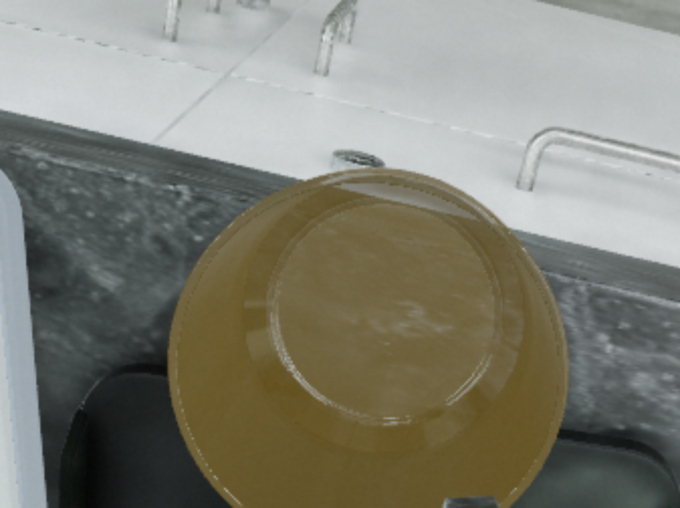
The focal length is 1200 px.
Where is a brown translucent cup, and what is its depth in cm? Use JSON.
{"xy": [335, 337], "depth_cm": 40.4}
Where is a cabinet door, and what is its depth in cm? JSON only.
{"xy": [513, 53], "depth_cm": 82.1}
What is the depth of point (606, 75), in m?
0.825
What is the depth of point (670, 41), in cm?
105.4
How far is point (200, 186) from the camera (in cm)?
40.2
